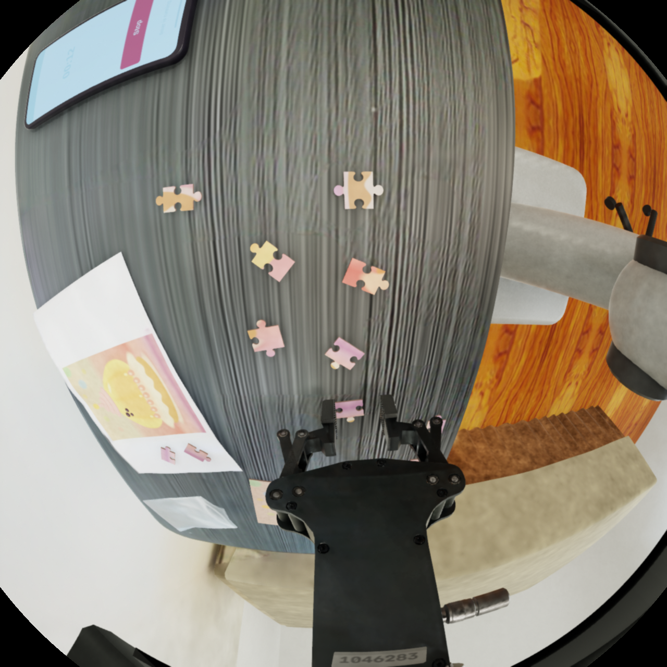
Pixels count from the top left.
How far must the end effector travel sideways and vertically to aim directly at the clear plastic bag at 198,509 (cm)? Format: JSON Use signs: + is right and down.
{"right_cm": -18.1, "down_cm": 19.6}
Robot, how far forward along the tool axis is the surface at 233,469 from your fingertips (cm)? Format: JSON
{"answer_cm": 2.3}
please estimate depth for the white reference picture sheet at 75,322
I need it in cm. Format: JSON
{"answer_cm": 17.3}
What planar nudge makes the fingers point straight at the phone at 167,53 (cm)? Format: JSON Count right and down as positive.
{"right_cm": -11.1, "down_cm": -22.7}
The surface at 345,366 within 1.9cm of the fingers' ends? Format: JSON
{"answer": false}
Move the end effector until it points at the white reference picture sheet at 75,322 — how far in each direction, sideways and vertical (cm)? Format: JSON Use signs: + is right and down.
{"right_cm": -23.0, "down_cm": -5.3}
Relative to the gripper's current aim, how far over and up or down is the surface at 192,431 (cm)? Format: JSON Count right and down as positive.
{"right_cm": -13.8, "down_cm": 5.2}
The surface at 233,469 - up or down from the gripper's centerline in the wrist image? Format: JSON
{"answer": "down"}
